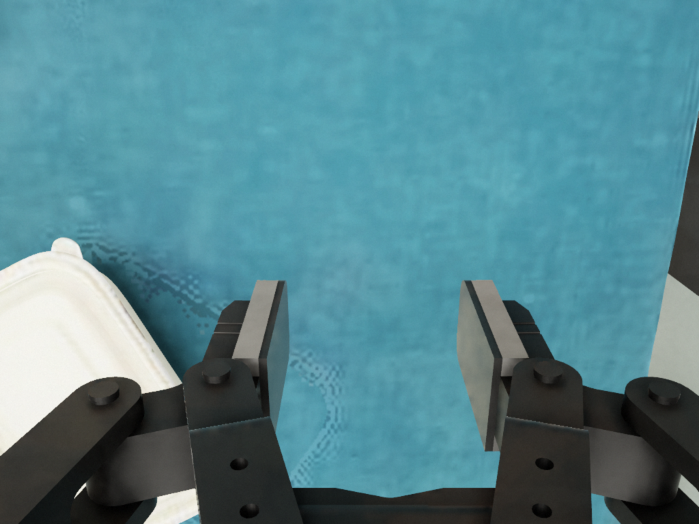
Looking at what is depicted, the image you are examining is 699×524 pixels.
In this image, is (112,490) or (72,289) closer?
(112,490)

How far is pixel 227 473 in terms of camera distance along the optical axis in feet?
0.303

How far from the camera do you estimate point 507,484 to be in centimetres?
9.0

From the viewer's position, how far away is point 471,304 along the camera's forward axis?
15.2cm

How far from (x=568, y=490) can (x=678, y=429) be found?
0.100 feet

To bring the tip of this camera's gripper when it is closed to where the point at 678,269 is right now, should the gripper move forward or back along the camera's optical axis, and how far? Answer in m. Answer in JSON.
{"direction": "forward", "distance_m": 0.450}

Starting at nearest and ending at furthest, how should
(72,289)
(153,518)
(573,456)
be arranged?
(573,456), (72,289), (153,518)

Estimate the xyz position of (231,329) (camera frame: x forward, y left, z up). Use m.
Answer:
(0.147, 0.025, -0.014)

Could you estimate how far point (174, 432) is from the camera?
11.7 centimetres

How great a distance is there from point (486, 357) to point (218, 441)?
6.0cm

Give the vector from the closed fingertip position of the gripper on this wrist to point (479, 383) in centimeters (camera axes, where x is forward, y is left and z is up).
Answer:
(-2.0, -2.1, -1.0)

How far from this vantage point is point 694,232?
592mm

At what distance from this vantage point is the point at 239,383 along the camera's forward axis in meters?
0.120

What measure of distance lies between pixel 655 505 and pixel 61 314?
0.347 m

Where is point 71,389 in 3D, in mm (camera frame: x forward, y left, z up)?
(406, 164, -75)

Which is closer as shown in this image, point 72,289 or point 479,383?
point 479,383

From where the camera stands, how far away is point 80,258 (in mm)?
384

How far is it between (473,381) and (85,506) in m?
0.081

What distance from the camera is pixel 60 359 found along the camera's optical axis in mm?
400

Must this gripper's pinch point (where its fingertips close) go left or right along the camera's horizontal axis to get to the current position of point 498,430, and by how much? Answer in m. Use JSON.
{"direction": "right", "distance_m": 0.023}

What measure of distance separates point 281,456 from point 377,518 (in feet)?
0.051

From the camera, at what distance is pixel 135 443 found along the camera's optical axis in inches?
4.56

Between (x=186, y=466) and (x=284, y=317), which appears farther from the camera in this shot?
(x=284, y=317)

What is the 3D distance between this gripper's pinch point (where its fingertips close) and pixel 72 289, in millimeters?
280

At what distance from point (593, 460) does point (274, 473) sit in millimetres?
60

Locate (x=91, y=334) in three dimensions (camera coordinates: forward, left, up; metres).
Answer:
(0.394, 0.148, -0.042)

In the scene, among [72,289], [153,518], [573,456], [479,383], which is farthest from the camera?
[153,518]
